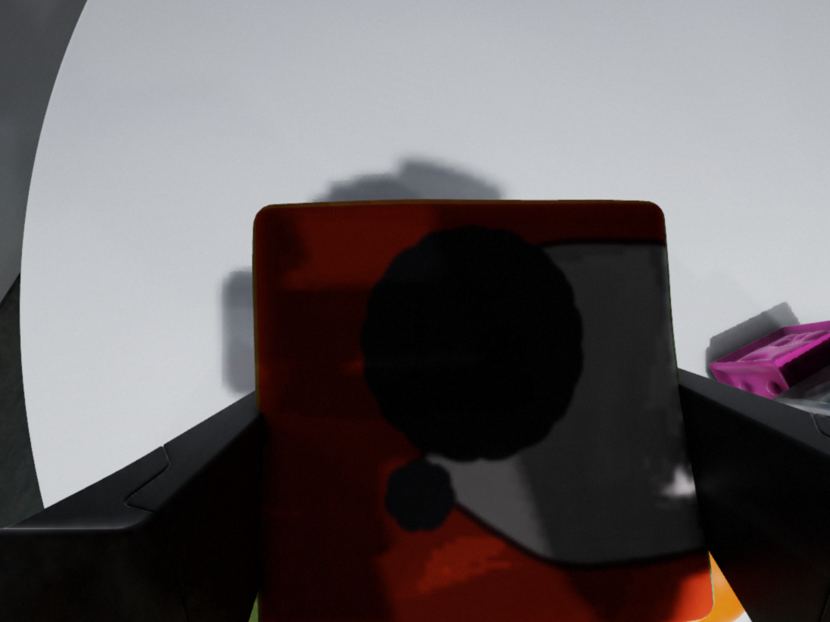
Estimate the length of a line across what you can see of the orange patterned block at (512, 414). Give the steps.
True span ≈ 7.2 cm
Edges: (263, 434), (679, 401)
Apparent span = √((679 − 263)² + (434 − 401)²) = 417 px
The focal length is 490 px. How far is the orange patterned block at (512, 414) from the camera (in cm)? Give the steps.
Depth = focal length × true span ÷ apparent span = 490 × 7.2 ÷ 417 = 8.5 cm
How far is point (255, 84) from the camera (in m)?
0.321
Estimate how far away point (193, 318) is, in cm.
29.7
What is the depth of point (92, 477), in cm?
28.2
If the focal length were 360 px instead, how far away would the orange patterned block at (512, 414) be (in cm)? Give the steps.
Depth = focal length × true span ÷ apparent span = 360 × 7.2 ÷ 417 = 6.2 cm
